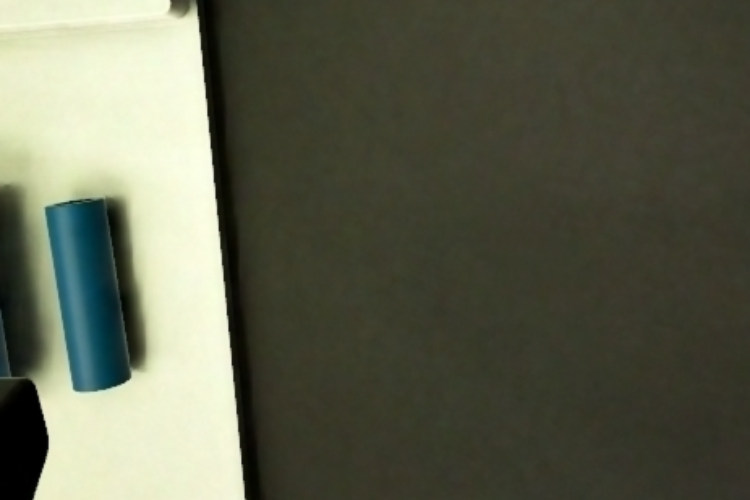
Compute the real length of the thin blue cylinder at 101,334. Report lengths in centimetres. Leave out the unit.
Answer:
5.0
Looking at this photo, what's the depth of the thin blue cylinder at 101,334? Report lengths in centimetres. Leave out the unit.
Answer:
23.3
